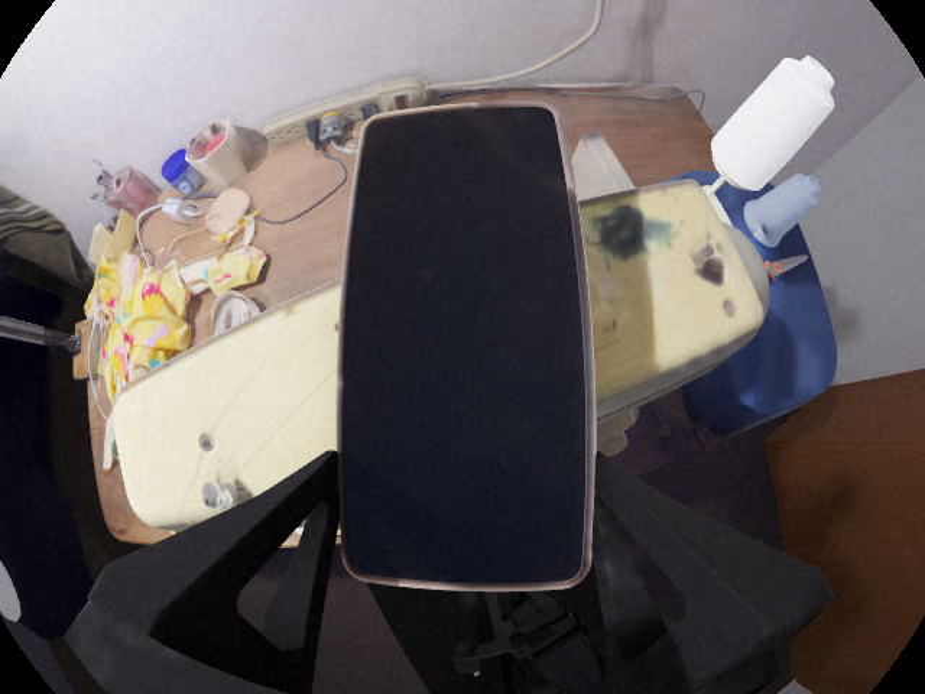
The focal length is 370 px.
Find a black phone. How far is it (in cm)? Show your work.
Position in the image: (469, 339)
Opposite edges: (337, 346), (594, 346)
Apparent size = 594 - 337 = 257 px
Physical size: about 7.7 cm
Depth = focal length * physical size / apparent size = 370 * 7.7 / 257 = 11.1 cm
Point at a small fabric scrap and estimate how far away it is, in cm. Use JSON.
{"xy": [246, 226], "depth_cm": 45.2}
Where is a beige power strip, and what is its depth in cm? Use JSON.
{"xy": [418, 97], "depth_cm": 46.7}
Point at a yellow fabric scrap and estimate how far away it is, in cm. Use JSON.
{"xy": [243, 263], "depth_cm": 42.2}
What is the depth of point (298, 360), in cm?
13.9
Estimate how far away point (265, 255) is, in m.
0.434
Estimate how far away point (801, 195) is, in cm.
27.3
